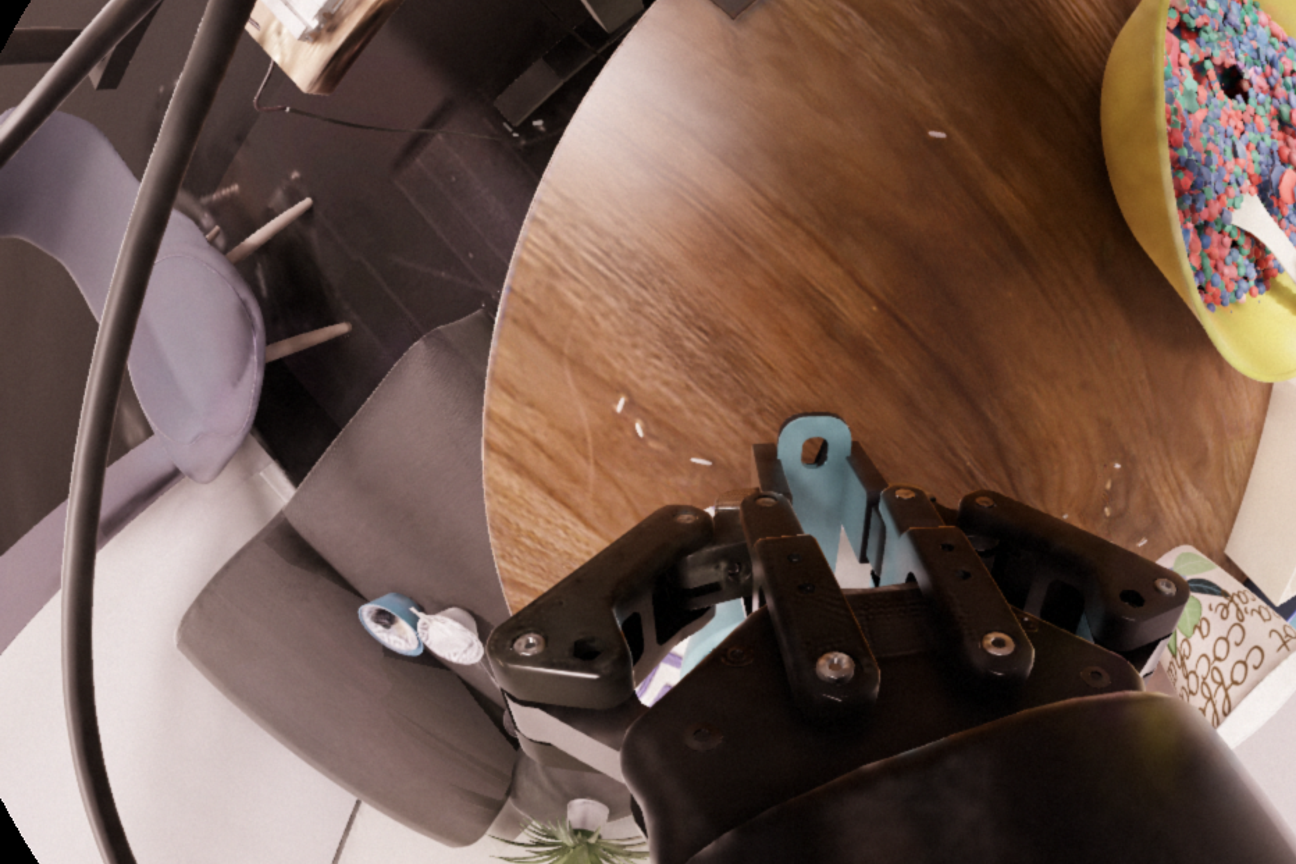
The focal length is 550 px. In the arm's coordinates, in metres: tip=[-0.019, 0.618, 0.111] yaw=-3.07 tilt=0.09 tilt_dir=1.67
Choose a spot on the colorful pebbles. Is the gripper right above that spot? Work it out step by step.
Colorful pebbles: pixel (1221, 130)
Where the gripper would land: (785, 413)
Error right in the image ≈ 0.177 m
Error up in the image ≈ 0.131 m
Image right, in the arm's axes = (cos(yaw), sin(yaw)) = (cos(-3.07), sin(-3.07)) = (-0.997, -0.072)
Image up, in the arm's axes = (-sin(yaw), cos(yaw)) = (0.072, -0.997)
Move = error right * image right + error up * image up = 0.177 * (-0.997, -0.072) + 0.131 * (0.072, -0.997) = (-0.167, -0.143) m
New position = tip + move = (-0.019, 0.618) + (-0.167, -0.143) = (-0.186, 0.475) m
Length of the move = sqrt((-0.167)^2 + (-0.143)^2) = 0.220 m
Lined up (within 0.02 m)? 0.220 >= 0.02, so no
